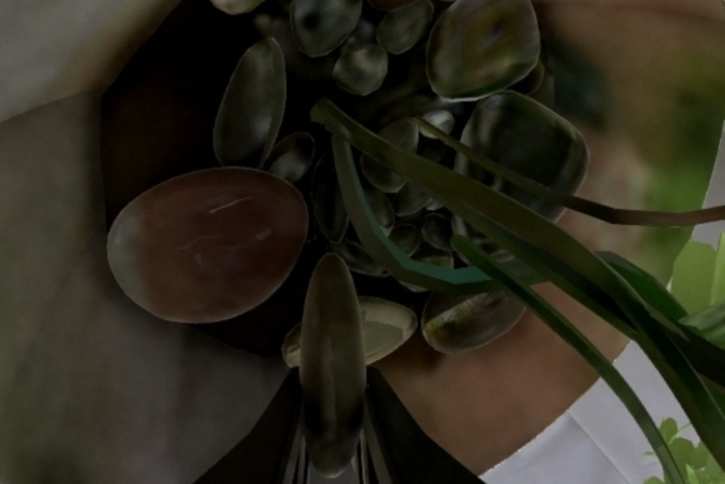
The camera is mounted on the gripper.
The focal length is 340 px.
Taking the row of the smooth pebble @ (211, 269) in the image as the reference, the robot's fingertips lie below it.
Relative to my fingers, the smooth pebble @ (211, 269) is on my left.
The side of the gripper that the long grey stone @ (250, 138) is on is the left.
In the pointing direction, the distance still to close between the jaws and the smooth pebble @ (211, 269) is 0.007 m.
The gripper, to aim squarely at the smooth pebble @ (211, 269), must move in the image up.
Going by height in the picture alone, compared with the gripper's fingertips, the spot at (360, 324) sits higher.
